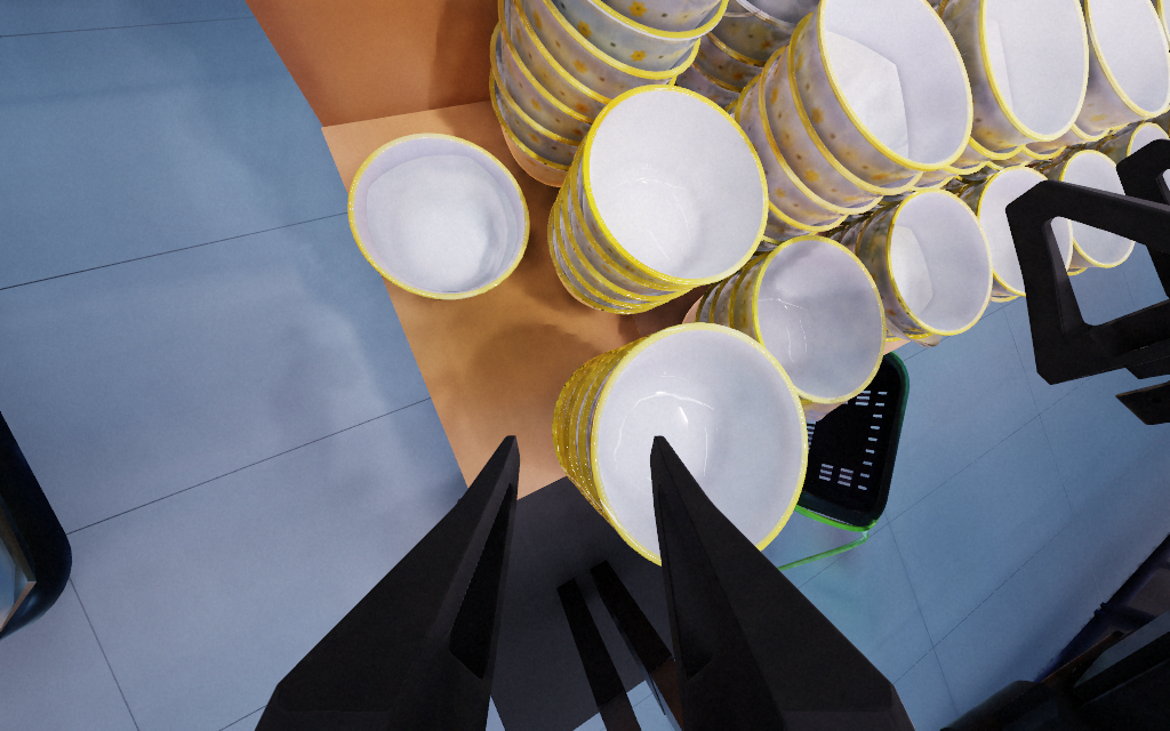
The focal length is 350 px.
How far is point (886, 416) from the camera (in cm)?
104.2
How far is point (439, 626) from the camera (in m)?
0.062
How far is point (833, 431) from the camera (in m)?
1.166
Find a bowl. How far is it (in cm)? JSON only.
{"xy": [642, 159], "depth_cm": 24.9}
